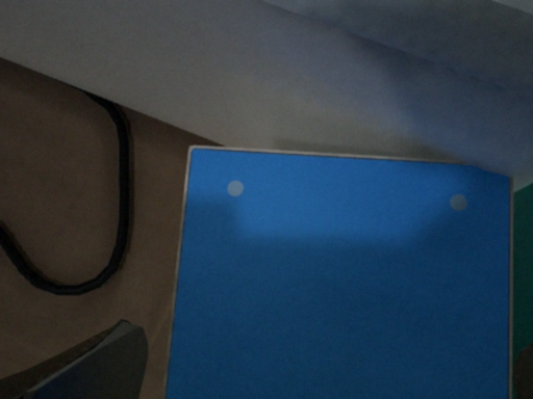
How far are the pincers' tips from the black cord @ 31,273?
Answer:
12.8 cm.
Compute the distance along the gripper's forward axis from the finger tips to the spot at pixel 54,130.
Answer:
10.1 cm.
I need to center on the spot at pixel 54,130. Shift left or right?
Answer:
Left.
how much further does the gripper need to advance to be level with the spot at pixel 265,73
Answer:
2.6 cm.
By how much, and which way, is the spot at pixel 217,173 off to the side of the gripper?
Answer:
Left by 2.5 cm.
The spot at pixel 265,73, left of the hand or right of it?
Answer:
Left.
